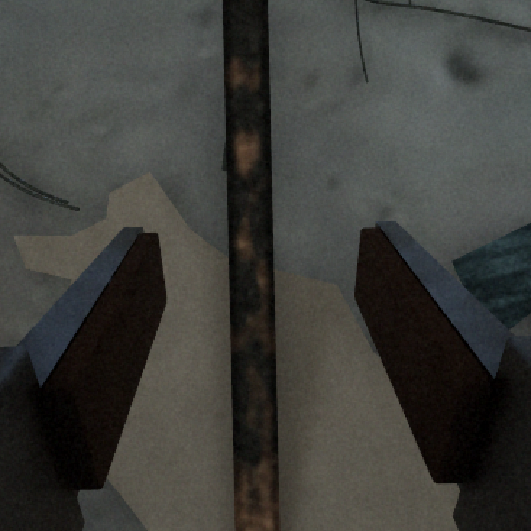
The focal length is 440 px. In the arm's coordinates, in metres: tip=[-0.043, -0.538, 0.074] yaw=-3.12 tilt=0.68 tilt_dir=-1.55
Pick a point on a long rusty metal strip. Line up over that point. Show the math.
Long rusty metal strip: pixel (249, 146)
Going straight down, the gripper lands at: (259, 296)
Gap right in the image ≈ -0.001 m
Gap up in the image ≈ 0.039 m
Image right, in the arm's axes = (cos(yaw), sin(yaw)) = (cos(-3.12), sin(-3.12)) = (-1.000, -0.022)
Image up, in the arm's axes = (-sin(yaw), cos(yaw)) = (0.022, -1.000)
Move = gap right × image right + gap up × image up = -0.001 × (-1.000, -0.022) + 0.039 × (0.022, -1.000) = (0.002, -0.039) m
Goal = tip + move = (-0.043, -0.538) + (0.002, -0.039) = (-0.041, -0.577) m
Length of the move = √(0.002² + (-0.039)²) = 0.039 m
Lined up to begin with (within 0.02 m)? 0.039 ≥ 0.02, so no
